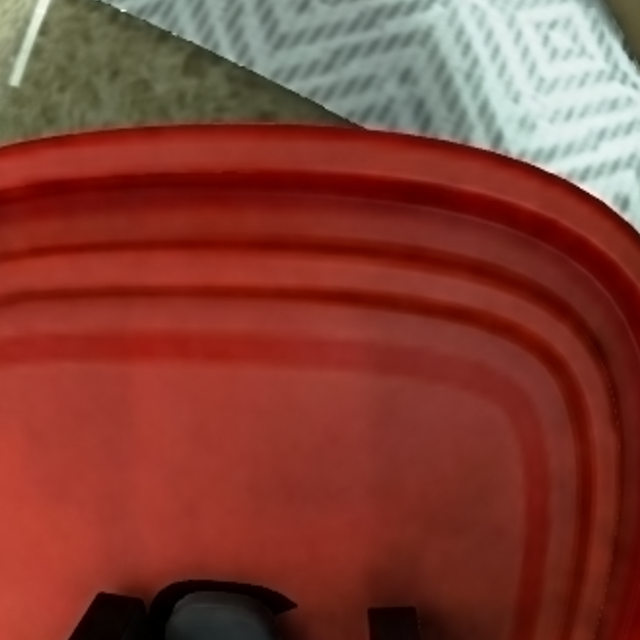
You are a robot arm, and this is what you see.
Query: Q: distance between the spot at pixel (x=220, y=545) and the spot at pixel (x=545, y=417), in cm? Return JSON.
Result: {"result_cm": 5.2}
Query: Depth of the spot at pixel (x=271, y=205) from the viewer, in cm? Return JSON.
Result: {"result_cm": 7.5}
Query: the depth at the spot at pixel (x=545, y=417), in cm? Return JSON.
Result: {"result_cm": 7.8}
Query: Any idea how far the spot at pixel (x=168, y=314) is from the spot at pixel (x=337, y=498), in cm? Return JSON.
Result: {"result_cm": 3.5}
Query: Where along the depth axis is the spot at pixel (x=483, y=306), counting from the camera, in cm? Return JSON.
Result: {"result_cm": 7.3}
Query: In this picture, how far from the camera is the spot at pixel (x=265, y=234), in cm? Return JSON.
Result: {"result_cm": 7.6}
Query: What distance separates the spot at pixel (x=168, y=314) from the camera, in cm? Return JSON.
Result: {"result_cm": 7.7}
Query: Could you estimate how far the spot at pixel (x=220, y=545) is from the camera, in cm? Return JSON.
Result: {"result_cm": 8.2}
